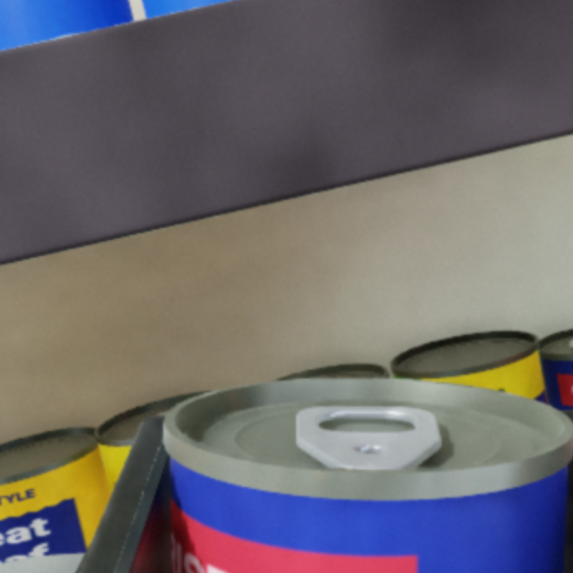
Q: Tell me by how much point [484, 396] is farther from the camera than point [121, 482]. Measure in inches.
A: Approximately 1 inch.
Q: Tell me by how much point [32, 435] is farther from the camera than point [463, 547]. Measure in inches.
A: Approximately 12 inches.
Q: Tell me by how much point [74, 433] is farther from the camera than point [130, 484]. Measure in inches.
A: Approximately 11 inches.
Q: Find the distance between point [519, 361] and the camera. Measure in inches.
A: Approximately 12 inches.
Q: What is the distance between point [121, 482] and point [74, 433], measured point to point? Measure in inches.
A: Approximately 12 inches.
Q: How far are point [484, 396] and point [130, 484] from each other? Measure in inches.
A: Approximately 2 inches.
